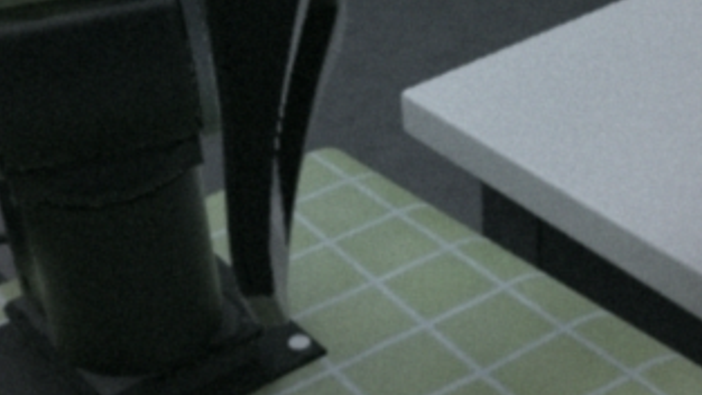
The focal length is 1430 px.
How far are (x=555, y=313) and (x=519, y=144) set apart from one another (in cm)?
14.4

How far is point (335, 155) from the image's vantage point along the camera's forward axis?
75.6cm

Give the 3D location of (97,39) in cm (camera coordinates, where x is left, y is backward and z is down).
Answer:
(9.3, -52.4, -5.8)

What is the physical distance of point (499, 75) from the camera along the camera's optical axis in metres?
0.816

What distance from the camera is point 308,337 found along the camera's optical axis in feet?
2.055

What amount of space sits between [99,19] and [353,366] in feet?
0.611

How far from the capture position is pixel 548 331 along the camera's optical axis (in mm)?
622

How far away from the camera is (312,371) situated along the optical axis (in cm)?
61.1

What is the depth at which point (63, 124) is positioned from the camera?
0.525 meters

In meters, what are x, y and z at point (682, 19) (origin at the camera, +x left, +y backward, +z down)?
(-0.201, -0.859, -0.108)

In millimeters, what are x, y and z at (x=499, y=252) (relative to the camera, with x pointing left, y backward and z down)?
(-70, -675, 26)

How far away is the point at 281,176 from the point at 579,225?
455mm

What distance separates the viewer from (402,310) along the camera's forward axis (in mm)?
641

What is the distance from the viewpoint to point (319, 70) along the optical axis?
28.7 centimetres

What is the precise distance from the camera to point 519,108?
30.81 inches

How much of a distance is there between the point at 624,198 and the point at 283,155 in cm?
44.8
